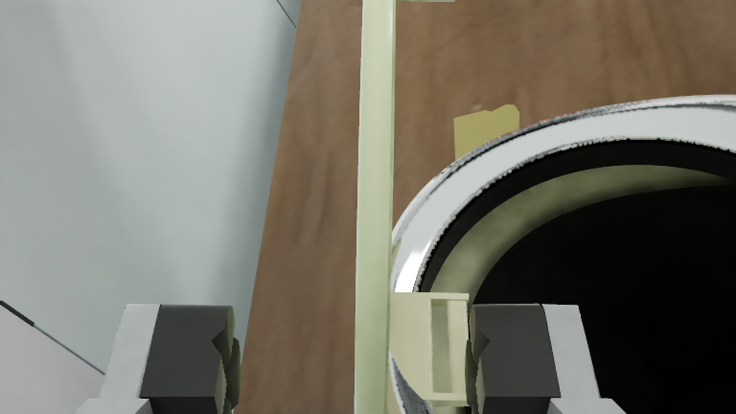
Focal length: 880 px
Please report how much more distance separates the camera from the point at (74,364) than from the point at (663,163). Measure in cm. Answer in a sentence. I'd say 20.5 centimeters.
At what distance from the camera does the point at (732,151) appear? Measure in cm. Tell me briefly. Approximately 19.9 centimeters.
How far off is the point at (154,383) from whoever took this picture? Measure in cm. Tell me briefly. Around 11.1 centimeters.
Find the depth of the point at (258,327). Measure in cm. Tell me briefly. Maybe 43.6 centimeters.
Could you work out the distance between the point at (258,327) and the point at (627,385)? Measure in cm. Answer in a sentence. They're about 20.0 centimeters apart.
Can you measure the point at (127,257) to the point at (74,364)? Measure in cm. Tell me briefly. Estimated: 7.3 centimeters.
depth of the point at (627,385)
Measure in cm. Answer in a sentence. It's about 29.4 centimeters away.
camera to the point at (127,257) distance pls
Measure in cm. Tell me briefly. About 47.0 centimeters from the camera.
